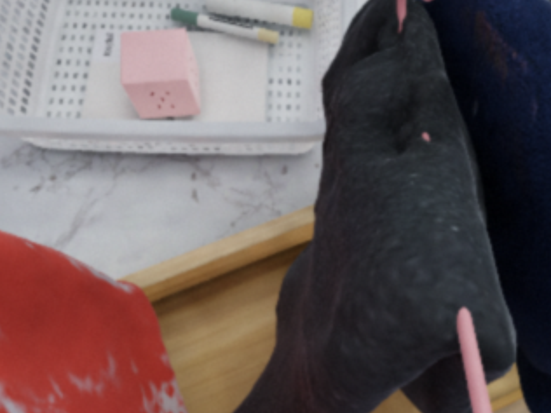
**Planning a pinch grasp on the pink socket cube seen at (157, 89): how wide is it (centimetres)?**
Roughly 7.6 cm.

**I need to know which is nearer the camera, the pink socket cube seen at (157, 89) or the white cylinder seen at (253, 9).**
The pink socket cube.

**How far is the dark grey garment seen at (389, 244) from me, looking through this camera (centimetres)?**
Roughly 15.0 cm.

